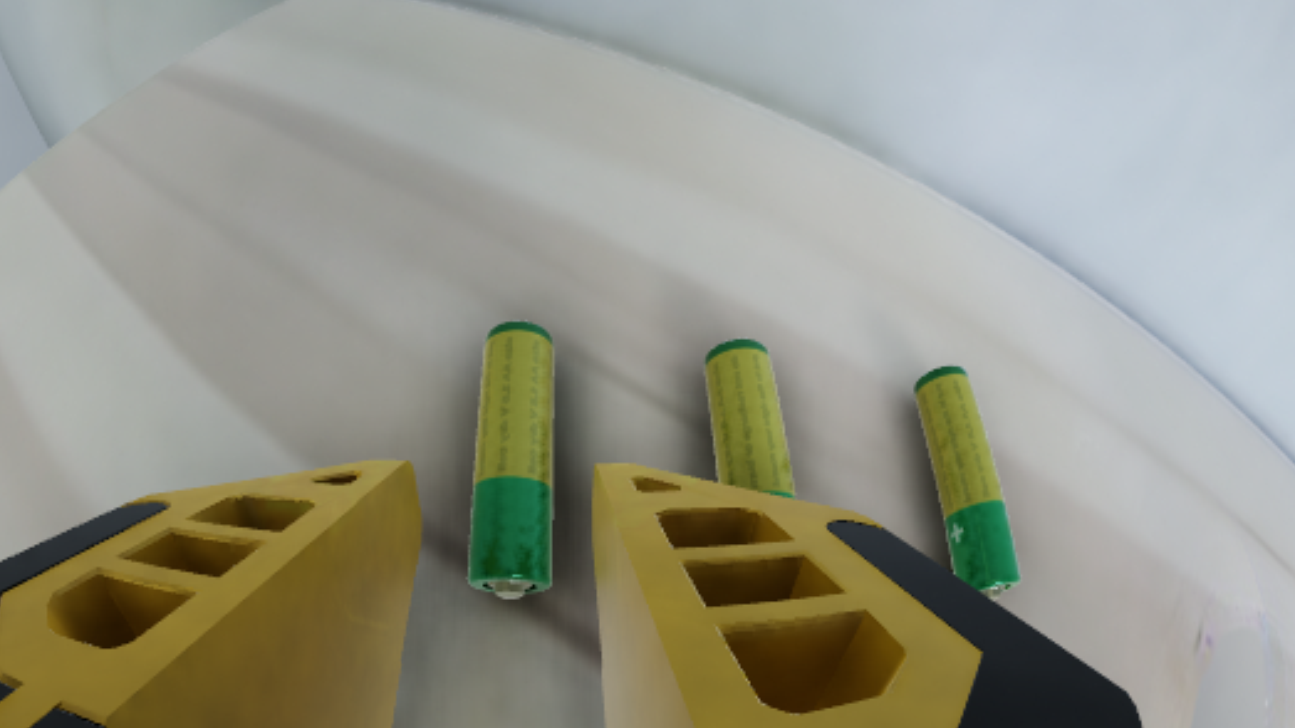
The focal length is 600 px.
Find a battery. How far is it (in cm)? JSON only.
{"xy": [521, 563], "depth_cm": 8.7}
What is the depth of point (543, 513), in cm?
9.4
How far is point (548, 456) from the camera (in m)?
0.101
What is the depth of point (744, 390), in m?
0.106
